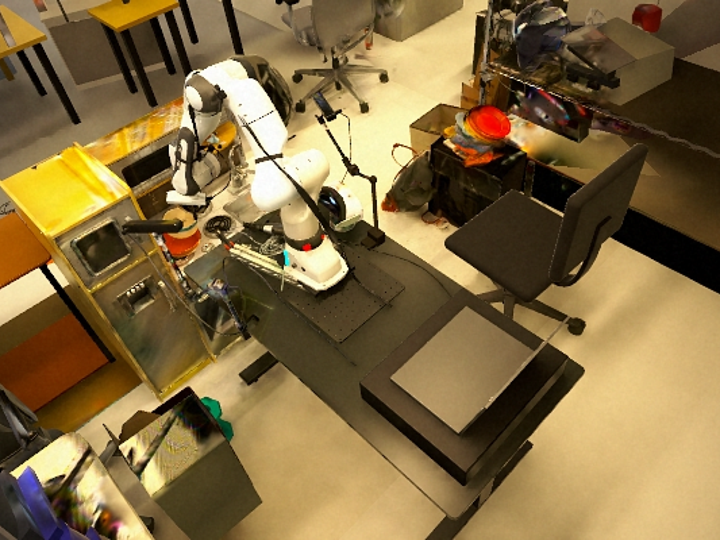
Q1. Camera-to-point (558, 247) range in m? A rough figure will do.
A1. approx. 1.9 m

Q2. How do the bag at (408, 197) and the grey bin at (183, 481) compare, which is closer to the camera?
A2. the grey bin

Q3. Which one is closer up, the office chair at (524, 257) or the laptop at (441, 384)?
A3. the laptop

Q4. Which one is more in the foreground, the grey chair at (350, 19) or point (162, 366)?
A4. point (162, 366)

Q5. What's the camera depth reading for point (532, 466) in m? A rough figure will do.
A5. approx. 2.2 m

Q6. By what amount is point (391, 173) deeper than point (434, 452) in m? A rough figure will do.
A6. approx. 1.9 m

